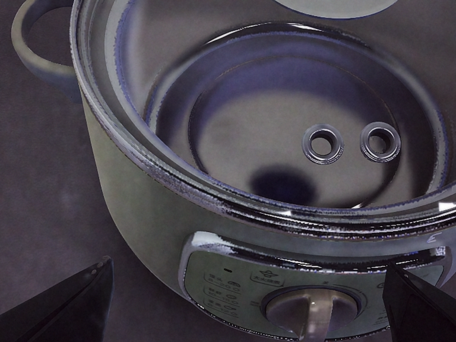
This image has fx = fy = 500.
Counting only the direction the gripper points, the spot at pixel x=373, y=259 is ahead of the jaw tips by 54 mm.
Measured sideways from the fingers, the position of the spot at pixel x=373, y=259 is 49 mm right.
The side offset from the fingertips to the spot at pixel x=363, y=278 works out to 46 mm right.
